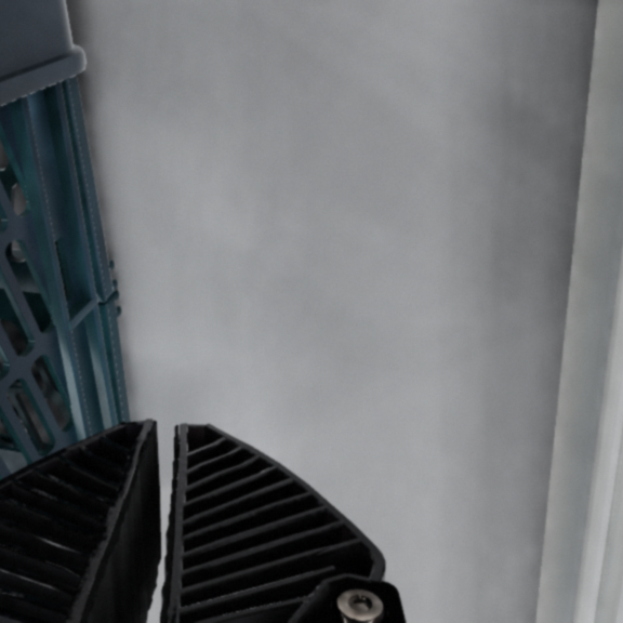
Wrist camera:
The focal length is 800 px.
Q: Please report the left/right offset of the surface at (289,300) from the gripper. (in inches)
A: Close to 1 inch right.
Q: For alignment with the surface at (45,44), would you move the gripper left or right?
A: Left.
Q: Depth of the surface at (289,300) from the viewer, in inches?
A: About 7 inches.
